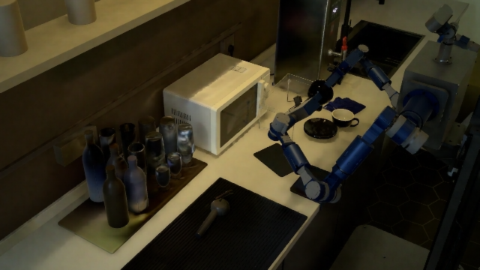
Q: From this vantage point, how far off is the dark bottle at (115, 207)?
[a] 10 ft [b] 6 ft
A: [b] 6 ft
Q: how wide is the dark bottle at (115, 207), more than 0.1 ft?
[a] No [b] Yes
A: [b] Yes
